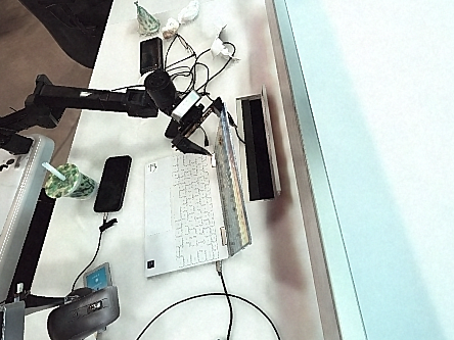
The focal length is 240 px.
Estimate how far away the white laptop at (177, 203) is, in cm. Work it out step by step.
Actual span ≈ 29.4 cm
Edge pixels: (171, 156), (187, 267)
Apparent span = sqrt((187 - 171)^2 + (267 - 156)^2) = 112 px
Distance = focal length * actual span / apparent span = 240 * 29.4 / 112 = 63.0 cm
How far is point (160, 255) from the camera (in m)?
0.587
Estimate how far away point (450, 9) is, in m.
0.777
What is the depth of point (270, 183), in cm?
76.6
